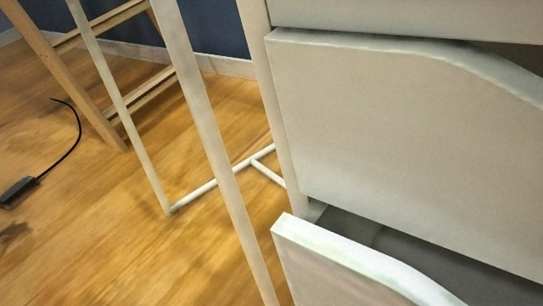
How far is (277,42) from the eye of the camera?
16.1 centimetres

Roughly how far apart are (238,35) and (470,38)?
4.050 feet

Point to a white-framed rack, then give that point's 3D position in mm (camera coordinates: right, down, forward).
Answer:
(174,33), at (-79, -97, 297)

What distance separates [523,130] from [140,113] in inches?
54.35

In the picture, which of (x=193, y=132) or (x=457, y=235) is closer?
(x=457, y=235)

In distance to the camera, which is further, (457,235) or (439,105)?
(457,235)

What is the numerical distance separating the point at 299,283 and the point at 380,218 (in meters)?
0.08

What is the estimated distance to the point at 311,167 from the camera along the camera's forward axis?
204 millimetres

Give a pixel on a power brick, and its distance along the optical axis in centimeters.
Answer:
(15, 194), 109.1 centimeters

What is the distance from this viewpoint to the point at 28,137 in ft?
4.65

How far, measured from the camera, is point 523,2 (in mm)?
105

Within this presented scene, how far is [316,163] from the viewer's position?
0.654 ft

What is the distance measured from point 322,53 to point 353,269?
4.24 inches

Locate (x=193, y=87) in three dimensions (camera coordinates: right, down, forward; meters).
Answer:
(-0.069, -0.058, 0.325)

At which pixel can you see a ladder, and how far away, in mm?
[44,48], 1010 mm

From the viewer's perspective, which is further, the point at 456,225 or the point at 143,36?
the point at 143,36

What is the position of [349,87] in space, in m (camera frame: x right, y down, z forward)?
(0.033, -0.027, 0.153)

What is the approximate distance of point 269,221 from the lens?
0.84 m

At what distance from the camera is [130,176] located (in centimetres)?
108.4

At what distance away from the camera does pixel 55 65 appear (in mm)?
1040
